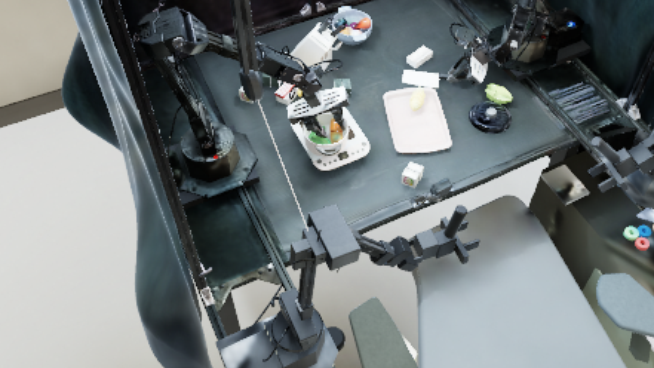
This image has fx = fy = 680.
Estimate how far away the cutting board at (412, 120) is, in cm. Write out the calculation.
Physical size ≈ 15.3 cm
Edges: (390, 126), (443, 114)
Apparent size = √((443 - 390)² + (126 - 114)²) = 54 px
Depth = focal length × physical size / apparent size = 680 × 15.3 / 54 = 192.7 cm
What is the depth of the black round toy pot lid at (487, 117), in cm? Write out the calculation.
Physical size ≈ 11.4 cm
Edges: (468, 117), (511, 117)
Apparent size = 511 - 468 = 43 px
Depth = focal length × physical size / apparent size = 680 × 11.4 / 43 = 180.3 cm
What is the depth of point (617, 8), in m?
1.786
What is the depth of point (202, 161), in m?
1.562
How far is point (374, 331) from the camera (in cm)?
146.4
